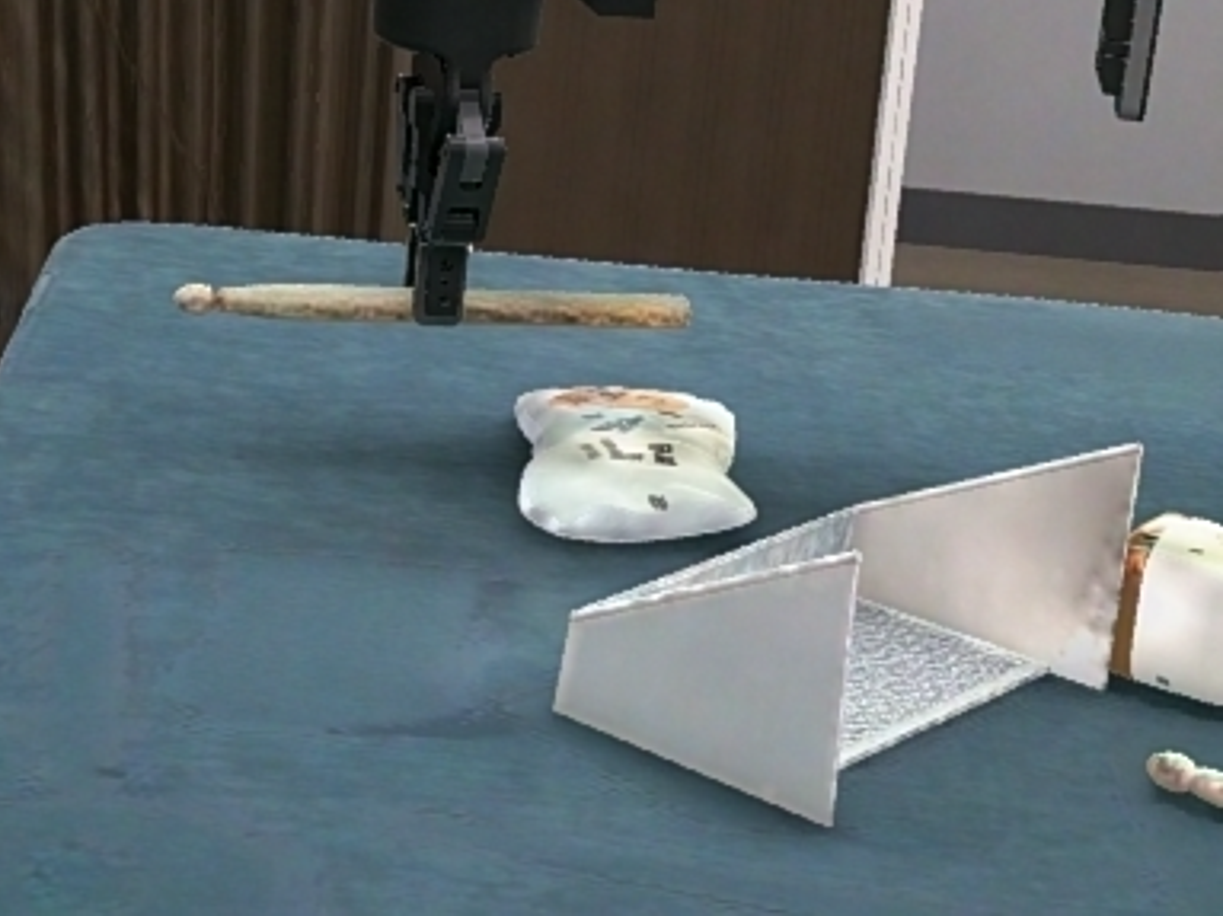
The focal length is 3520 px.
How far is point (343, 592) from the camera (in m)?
1.417
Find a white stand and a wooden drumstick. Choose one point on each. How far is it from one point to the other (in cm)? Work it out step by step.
White stand: pixel (806, 633), depth ≈ 122.5 cm
Wooden drumstick: pixel (525, 311), depth ≈ 157.9 cm
Difference across the image ≈ 12.5 cm
Depth difference = 157.9 - 122.5 = 35.4 cm
Total distance = √(difference across the image² + depth difference²) = √(12.5² + 35.4²) = 37.5 cm
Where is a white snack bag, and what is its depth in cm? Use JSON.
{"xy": [627, 442], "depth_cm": 154.6}
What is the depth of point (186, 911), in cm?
112.7
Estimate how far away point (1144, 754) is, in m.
1.320
